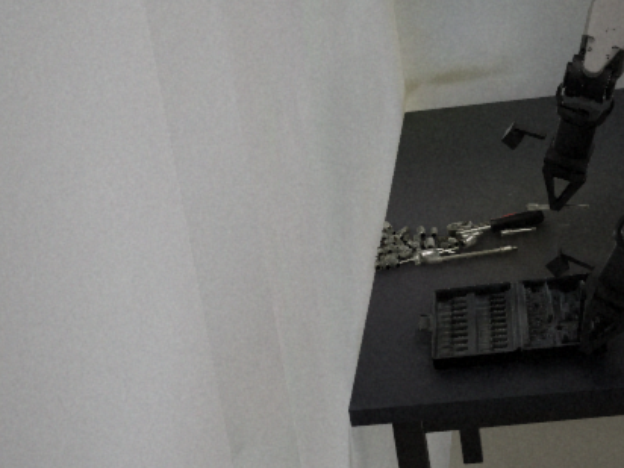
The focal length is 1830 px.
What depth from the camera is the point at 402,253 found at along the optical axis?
288.6 cm

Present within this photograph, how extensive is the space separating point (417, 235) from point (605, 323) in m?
0.530

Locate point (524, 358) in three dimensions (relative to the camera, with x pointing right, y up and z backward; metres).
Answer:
(0.290, -0.169, -2.497)

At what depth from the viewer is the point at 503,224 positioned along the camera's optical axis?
9.568ft

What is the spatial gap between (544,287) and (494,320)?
0.379ft

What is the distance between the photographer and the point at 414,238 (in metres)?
2.932

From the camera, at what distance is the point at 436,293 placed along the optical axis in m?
2.709

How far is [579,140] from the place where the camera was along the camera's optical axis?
2.757m

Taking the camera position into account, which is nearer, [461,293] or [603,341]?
[603,341]

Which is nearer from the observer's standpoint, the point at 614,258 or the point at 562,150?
the point at 614,258

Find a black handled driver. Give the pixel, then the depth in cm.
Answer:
(526, 218), 291.7 cm

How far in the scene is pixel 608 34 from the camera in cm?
272.0

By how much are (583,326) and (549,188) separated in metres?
0.425

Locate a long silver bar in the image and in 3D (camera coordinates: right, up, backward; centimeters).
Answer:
[503,249], at (29.7, -2.3, -284.2)

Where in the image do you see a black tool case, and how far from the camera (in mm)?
(488, 318), 2621 mm

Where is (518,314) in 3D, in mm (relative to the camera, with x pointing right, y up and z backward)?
(292, -113, -2591)

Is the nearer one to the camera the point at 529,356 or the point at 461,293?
the point at 529,356

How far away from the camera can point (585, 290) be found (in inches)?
96.79

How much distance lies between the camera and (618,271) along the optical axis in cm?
240.3

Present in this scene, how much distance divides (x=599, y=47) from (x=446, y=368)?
55.6 cm
